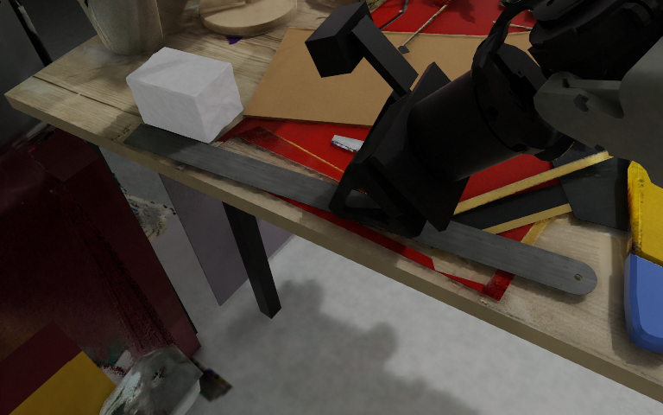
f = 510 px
[INFO] the black gold-edged strip @ [489, 216] range from camera (inches): 15.5
[INFO] sensor-to-steel ruler @ [548, 270] distance (inches): 13.9
[INFO] depth reading for pixel [521, 195] (inches): 15.9
[INFO] range to pixel [510, 60] (inches): 11.1
